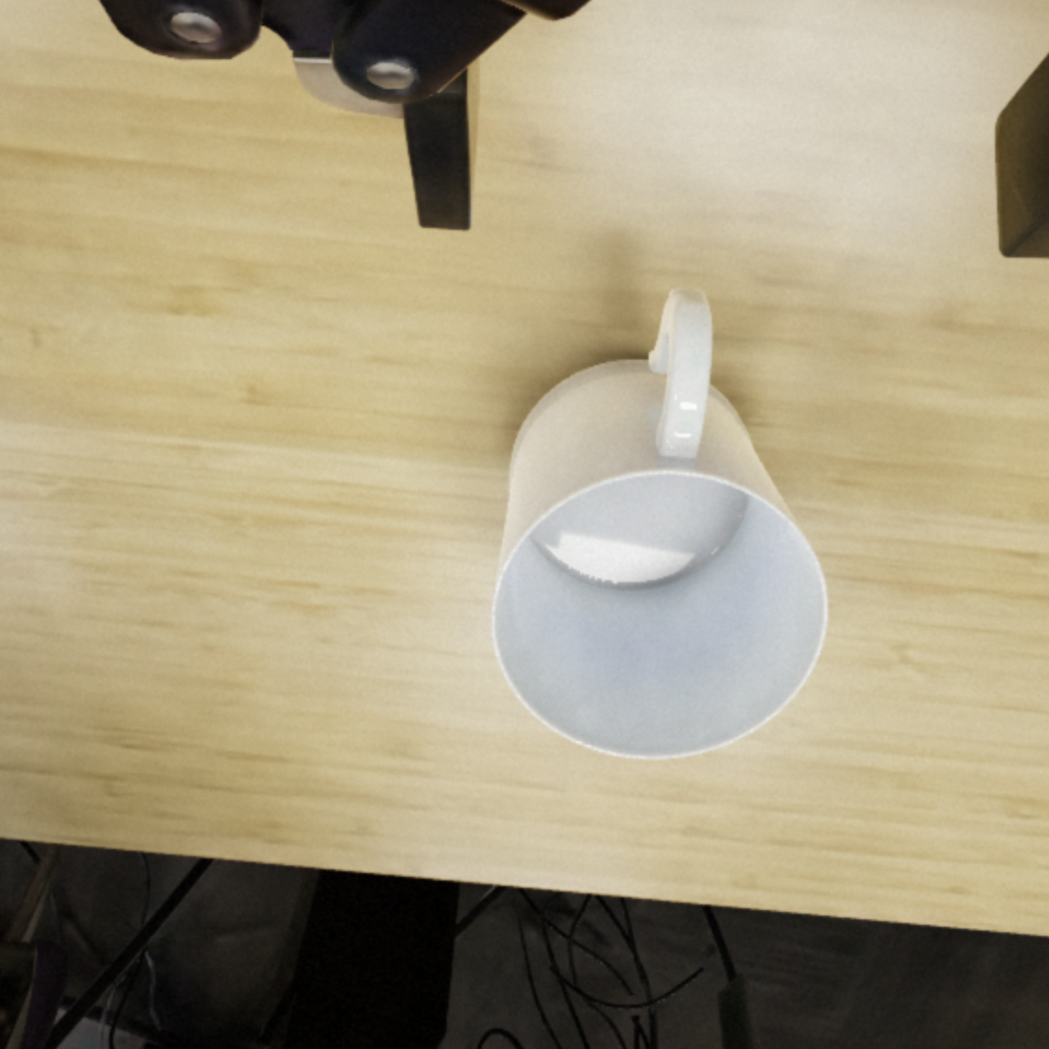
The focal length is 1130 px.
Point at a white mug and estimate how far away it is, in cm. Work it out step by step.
Location: (627, 519)
Edges: (559, 382), (717, 748)
Size in pixels = √((717 - 559)² + (748 - 382)²) = 399 px
Real size ≈ 10.1 cm
Depth = focal length · real size / size in pixels = 1130 · 10.1 / 399 = 28.6 cm
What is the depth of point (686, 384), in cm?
23.0
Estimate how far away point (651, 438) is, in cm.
24.7
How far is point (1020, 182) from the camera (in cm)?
15.0
